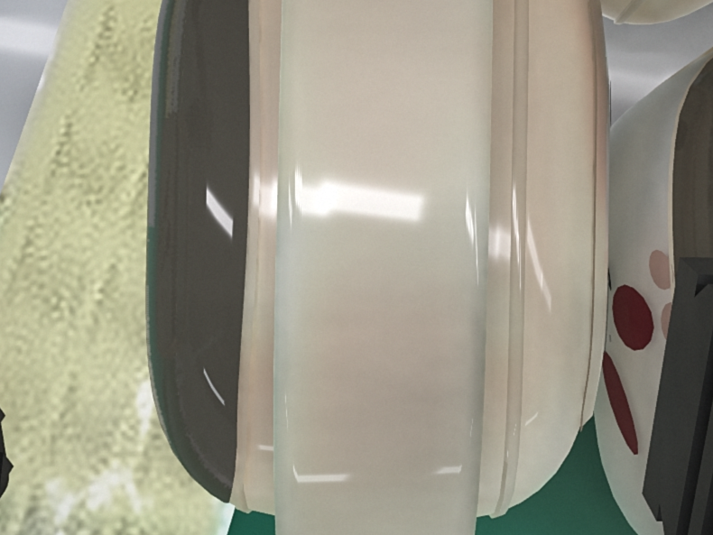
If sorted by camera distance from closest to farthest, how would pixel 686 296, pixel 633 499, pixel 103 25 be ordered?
pixel 686 296 < pixel 633 499 < pixel 103 25

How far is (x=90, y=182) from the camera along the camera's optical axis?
0.638 feet

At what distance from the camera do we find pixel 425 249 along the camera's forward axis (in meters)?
0.07

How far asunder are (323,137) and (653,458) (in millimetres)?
42

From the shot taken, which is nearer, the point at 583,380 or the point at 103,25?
the point at 583,380

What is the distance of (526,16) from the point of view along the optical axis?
114 millimetres

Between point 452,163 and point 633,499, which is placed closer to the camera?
point 452,163

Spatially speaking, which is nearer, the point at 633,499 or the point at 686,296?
the point at 686,296

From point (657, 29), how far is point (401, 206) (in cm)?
15.4

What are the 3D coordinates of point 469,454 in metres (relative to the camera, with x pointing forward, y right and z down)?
(0.076, 0.011, 0.018)

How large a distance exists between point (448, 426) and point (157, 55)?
0.259 feet

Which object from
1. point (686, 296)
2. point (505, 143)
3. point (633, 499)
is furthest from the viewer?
point (633, 499)

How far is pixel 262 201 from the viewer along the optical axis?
11.3cm

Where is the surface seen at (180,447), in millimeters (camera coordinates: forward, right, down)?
(121, -26, 27)

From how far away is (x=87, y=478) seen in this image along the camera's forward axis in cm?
19.1

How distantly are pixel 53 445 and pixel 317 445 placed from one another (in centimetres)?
13.7

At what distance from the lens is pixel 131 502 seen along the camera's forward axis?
0.19 meters

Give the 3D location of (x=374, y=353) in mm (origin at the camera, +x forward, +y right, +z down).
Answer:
(74, 2, 8)

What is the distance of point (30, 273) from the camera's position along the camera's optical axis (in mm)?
194

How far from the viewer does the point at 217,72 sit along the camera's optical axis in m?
0.11

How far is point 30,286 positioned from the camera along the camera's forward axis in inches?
7.61

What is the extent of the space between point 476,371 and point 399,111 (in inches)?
0.99

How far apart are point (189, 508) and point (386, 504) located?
127 millimetres
